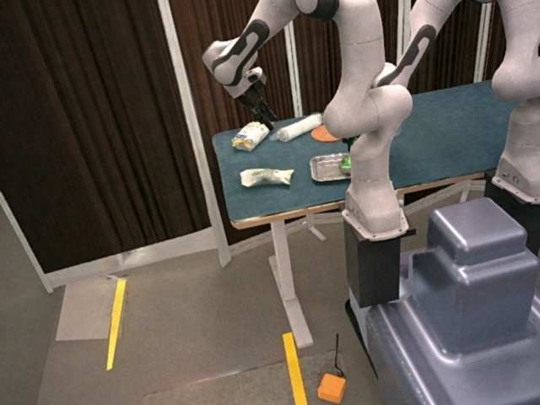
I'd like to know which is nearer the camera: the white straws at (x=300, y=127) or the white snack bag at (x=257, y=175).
The white snack bag

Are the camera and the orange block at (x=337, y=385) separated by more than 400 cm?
No

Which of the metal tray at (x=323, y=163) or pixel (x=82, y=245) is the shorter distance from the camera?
The metal tray at (x=323, y=163)

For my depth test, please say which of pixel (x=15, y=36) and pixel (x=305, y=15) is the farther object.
Pixel (x=15, y=36)

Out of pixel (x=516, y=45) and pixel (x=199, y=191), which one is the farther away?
Pixel (x=199, y=191)

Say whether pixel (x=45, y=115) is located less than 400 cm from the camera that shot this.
Yes

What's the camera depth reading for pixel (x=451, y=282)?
About 136 cm

